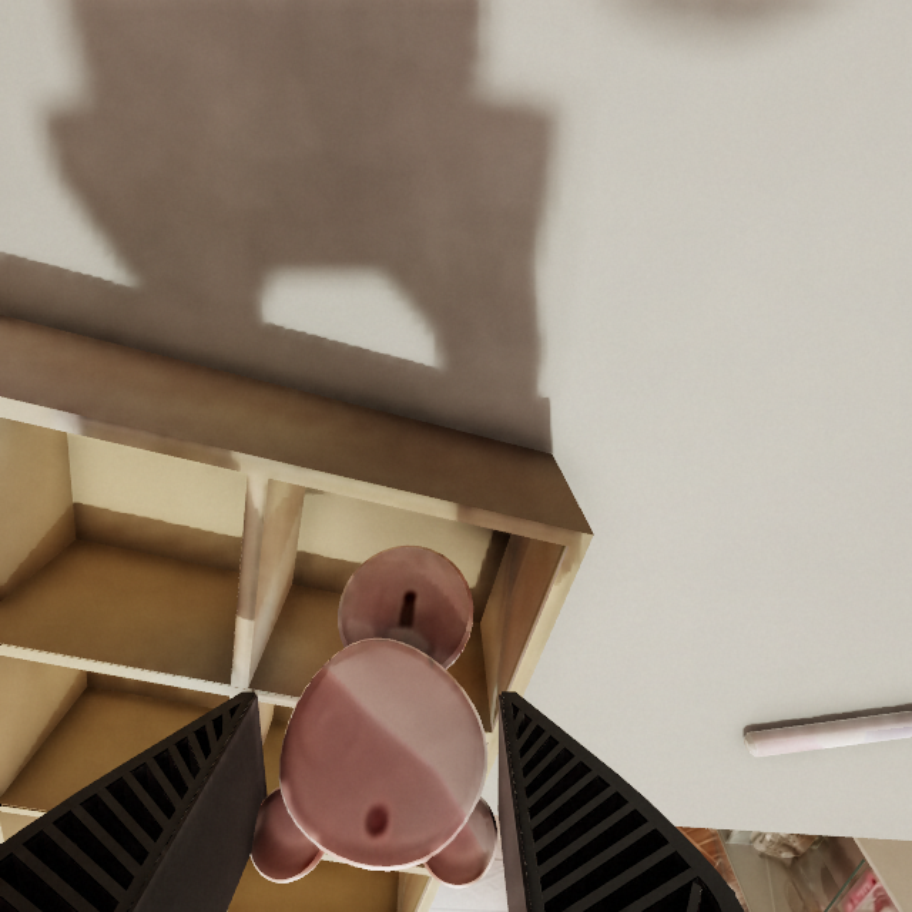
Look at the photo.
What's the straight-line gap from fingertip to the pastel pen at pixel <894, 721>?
0.222 metres
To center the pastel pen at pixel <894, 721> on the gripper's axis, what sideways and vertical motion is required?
0.190 metres to the right; 0.068 metres down
